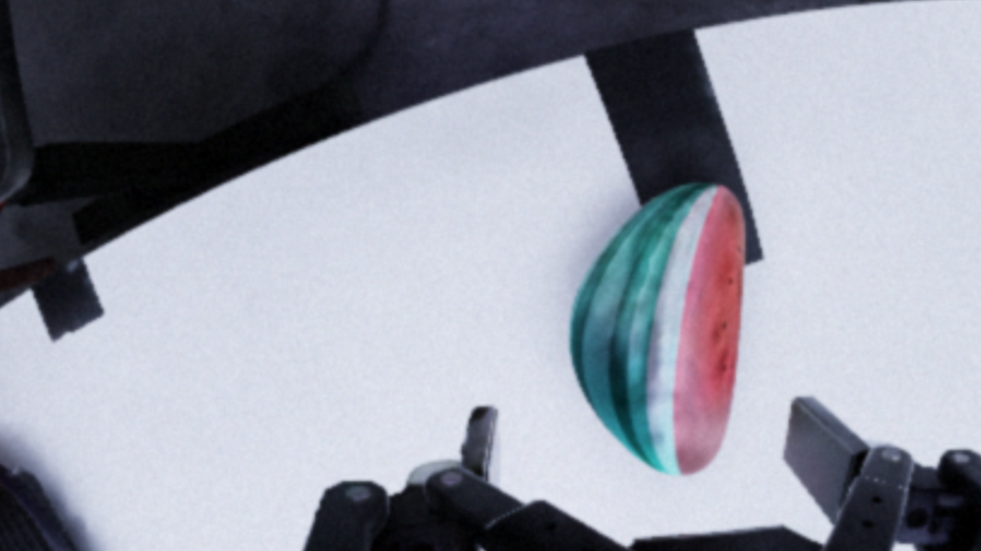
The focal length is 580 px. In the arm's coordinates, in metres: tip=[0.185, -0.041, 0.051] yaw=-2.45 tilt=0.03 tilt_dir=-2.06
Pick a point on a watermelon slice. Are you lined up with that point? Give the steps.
Watermelon slice: at (645, 282)
Spot straight below the gripper: (619, 373)
Offset right in the image ≈ 0.010 m
Offset up in the image ≈ 0.032 m
Image right, in the arm's axes = (cos(yaw), sin(yaw)) = (cos(-2.45), sin(-2.45)) = (-0.770, -0.638)
Image up, in the arm's axes = (-sin(yaw), cos(yaw)) = (0.638, -0.770)
Move = offset right × image right + offset up × image up = 0.010 × (-0.770, -0.638) + 0.032 × (0.638, -0.770) = (0.013, -0.031) m
Goal = tip + move = (0.185, -0.041) + (0.013, -0.031) = (0.198, -0.072) m
Distance to move = √(0.013² + (-0.031)²) = 0.034 m
Lined up (within 0.02 m)? 0.034 ≥ 0.02, so no
